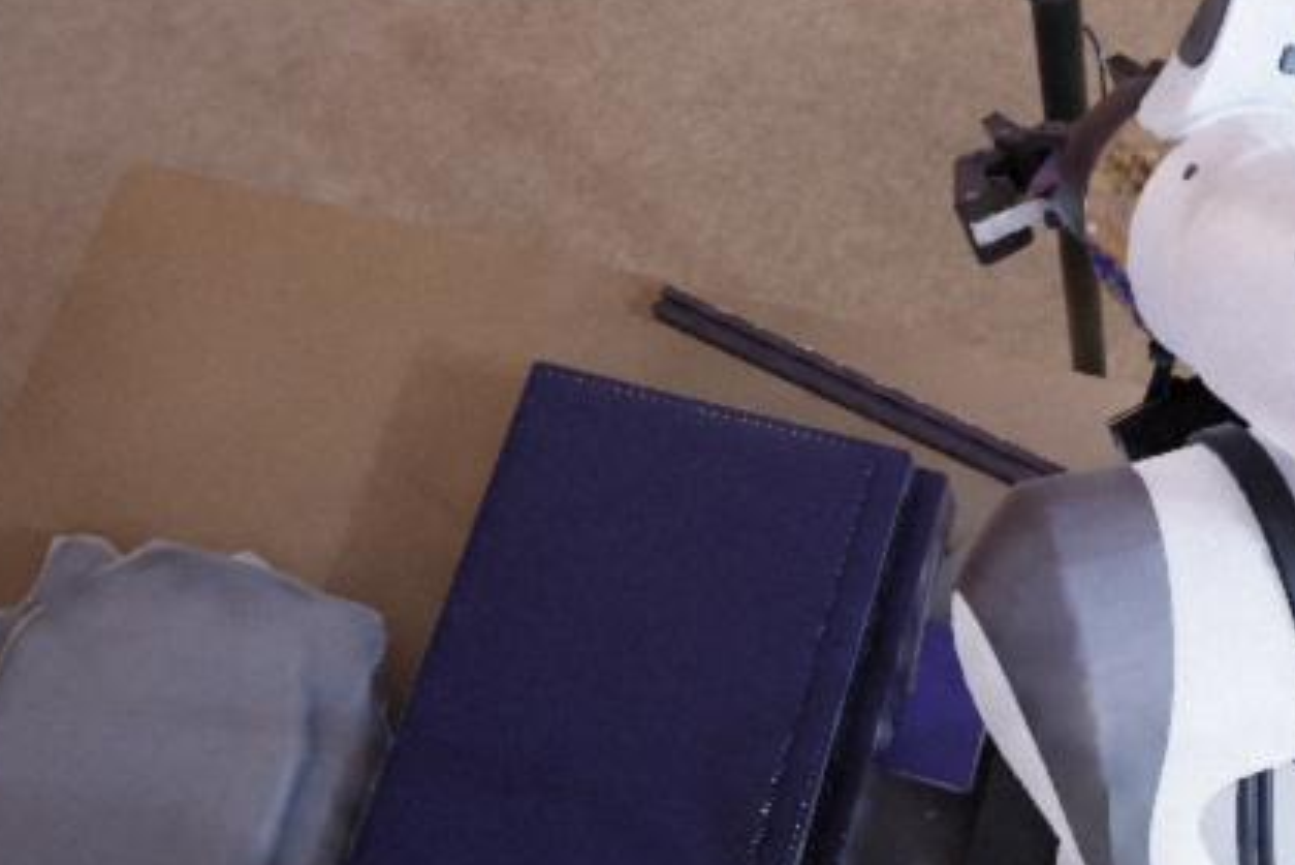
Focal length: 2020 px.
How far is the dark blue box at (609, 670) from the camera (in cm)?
139.1
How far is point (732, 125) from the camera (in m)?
2.564
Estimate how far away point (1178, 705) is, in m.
0.561
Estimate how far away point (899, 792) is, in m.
1.425
